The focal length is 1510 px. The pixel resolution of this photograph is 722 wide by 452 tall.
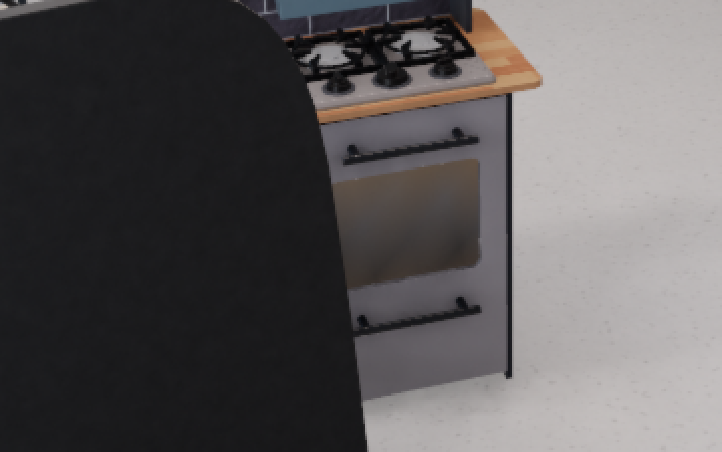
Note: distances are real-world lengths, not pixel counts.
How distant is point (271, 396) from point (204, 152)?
0.198 meters

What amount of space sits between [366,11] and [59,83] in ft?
4.639

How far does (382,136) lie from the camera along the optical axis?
2143 millimetres

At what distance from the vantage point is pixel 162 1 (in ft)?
3.208

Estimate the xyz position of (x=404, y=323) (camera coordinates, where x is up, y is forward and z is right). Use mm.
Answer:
(-146, 2267, 65)

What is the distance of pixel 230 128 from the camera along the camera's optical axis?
102.8 cm

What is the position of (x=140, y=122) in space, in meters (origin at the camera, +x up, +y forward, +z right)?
(0.069, 0.996, -0.146)

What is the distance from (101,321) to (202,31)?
209 mm

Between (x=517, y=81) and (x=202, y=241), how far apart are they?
3.892 ft

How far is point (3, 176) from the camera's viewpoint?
965 mm

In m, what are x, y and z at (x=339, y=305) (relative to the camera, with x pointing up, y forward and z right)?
(-0.058, 1.111, -0.016)

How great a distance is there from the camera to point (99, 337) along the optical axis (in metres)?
1.031

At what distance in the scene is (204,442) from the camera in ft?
3.589

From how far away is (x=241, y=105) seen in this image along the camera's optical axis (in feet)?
3.367

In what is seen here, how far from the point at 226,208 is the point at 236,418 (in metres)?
0.161

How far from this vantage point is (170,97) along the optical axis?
1001mm

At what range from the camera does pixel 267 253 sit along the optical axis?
107.0 centimetres

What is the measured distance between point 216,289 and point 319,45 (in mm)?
1256
